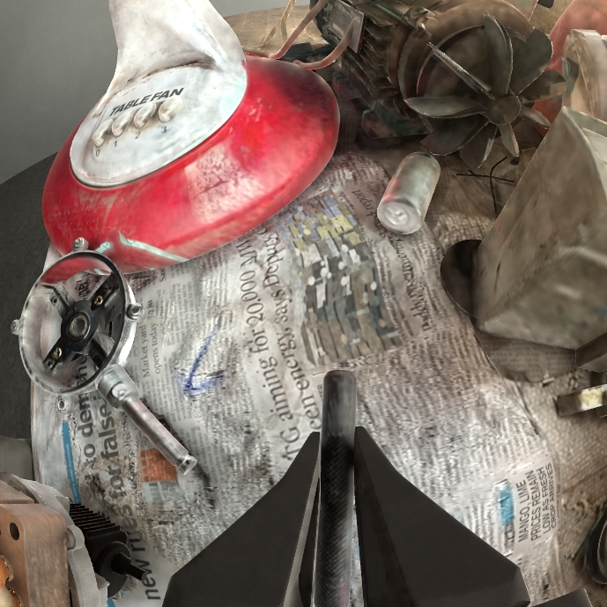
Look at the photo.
Between the wound stator at (35,554) and the spot at pixel (396,281), the lens is nearest to the wound stator at (35,554).
Measured from the camera, the closer of the spot at pixel (332,137) and the spot at pixel (567,223) is the spot at pixel (567,223).
Seen from the camera, the spot at pixel (398,323) lies at a depth of 16.3 centimeters.
The depth of the spot at pixel (235,492) is 13.4 centimeters.
Looking through the camera, the spot at pixel (571,445) is about 12.3 centimeters away.
Looking through the camera, the spot at pixel (575,294) is about 10.2 centimeters away.
